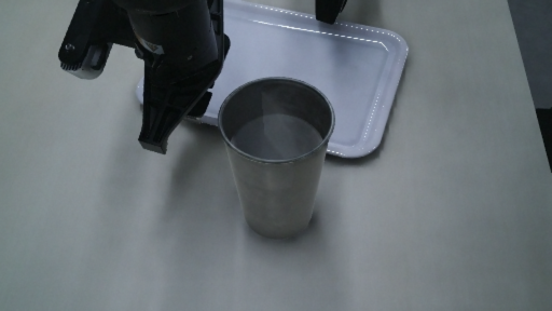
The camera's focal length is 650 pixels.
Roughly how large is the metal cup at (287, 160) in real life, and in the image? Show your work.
True size: about 13.3 cm
Endpoints: (263, 77), (307, 225)
Size in the image = sqrt((307 - 263)^2 + (225 - 77)^2) = 154 px
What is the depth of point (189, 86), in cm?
53.6
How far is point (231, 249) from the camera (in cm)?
56.2
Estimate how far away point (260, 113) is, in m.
0.540
